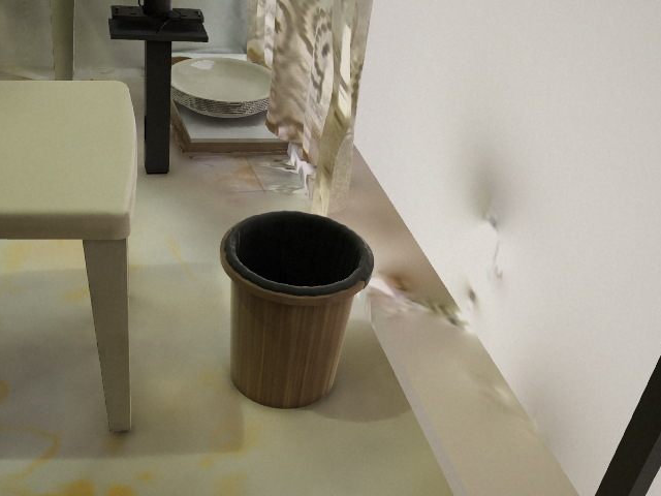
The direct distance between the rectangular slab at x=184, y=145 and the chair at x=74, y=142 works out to 0.91 m.
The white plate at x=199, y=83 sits 2.23 m from the camera.
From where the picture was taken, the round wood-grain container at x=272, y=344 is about 1.26 m away.
